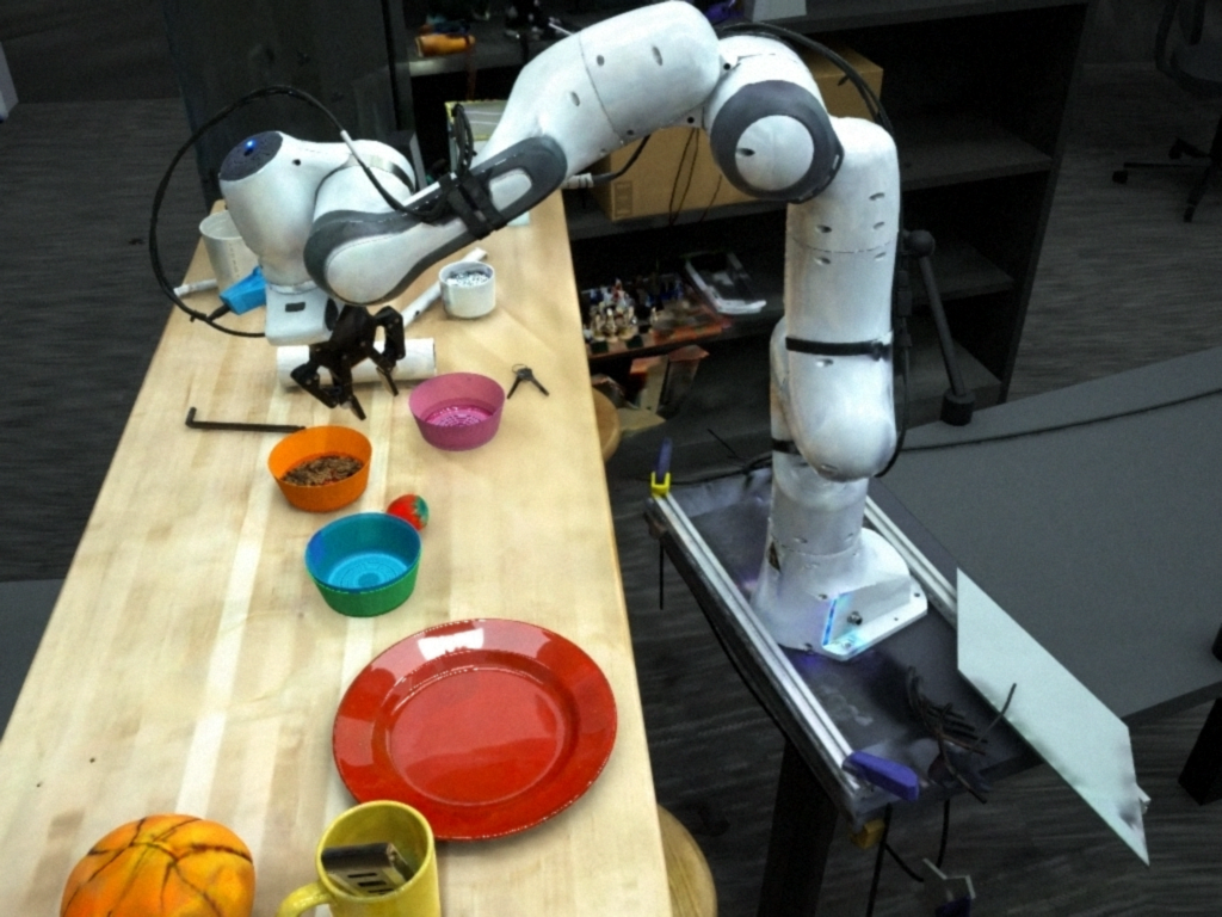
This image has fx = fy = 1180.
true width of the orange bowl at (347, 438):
0.12 m
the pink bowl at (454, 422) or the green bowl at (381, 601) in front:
the green bowl
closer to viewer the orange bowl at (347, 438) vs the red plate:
the red plate
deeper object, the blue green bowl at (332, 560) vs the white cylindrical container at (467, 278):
the white cylindrical container
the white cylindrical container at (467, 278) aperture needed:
0.08 m
